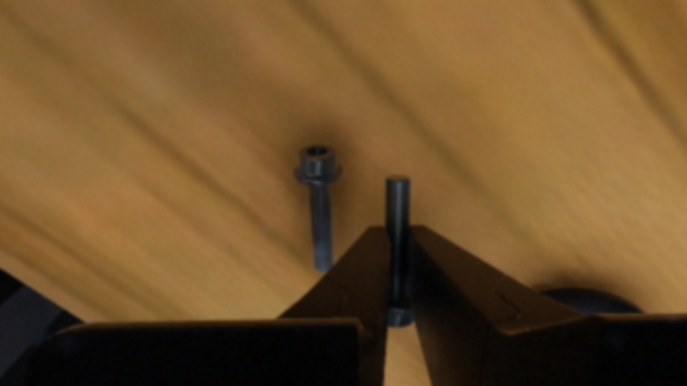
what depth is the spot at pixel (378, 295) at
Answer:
It's roughly 6.9 centimeters from the lens.
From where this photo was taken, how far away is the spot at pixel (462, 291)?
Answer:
7.0 centimeters or so.
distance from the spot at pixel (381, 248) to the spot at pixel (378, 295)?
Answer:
Straight line: 2.2 centimeters.
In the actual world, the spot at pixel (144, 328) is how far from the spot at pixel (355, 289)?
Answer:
Straight line: 3.9 centimeters.
